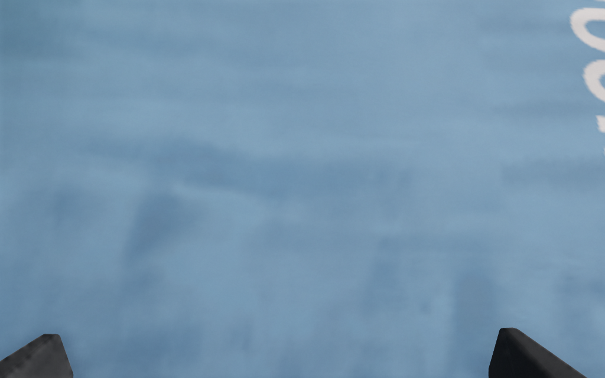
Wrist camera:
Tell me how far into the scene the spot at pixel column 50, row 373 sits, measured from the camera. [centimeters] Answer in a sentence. From where the picture was taken, the spot at pixel column 50, row 373 is about 9.2cm away.
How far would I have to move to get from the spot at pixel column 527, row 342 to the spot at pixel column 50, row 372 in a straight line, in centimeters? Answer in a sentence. Between the spot at pixel column 527, row 342 and the spot at pixel column 50, row 372, the distance is 9.1cm.
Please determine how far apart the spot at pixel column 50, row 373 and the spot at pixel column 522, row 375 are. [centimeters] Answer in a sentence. The distance separating the spot at pixel column 50, row 373 and the spot at pixel column 522, row 375 is roughly 8.9cm.
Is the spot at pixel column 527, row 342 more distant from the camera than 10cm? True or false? false
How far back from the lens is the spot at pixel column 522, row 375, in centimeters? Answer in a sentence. The spot at pixel column 522, row 375 has a depth from the camera of 8.3cm.
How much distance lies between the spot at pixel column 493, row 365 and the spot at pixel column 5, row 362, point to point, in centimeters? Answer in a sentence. The spot at pixel column 493, row 365 and the spot at pixel column 5, row 362 sit about 9.3cm from each other.
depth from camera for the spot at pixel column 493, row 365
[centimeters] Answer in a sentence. The spot at pixel column 493, row 365 appears at a camera distance of 9.6cm.
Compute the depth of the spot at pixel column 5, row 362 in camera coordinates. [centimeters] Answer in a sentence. The distance between the lens and the spot at pixel column 5, row 362 is 8.3cm.
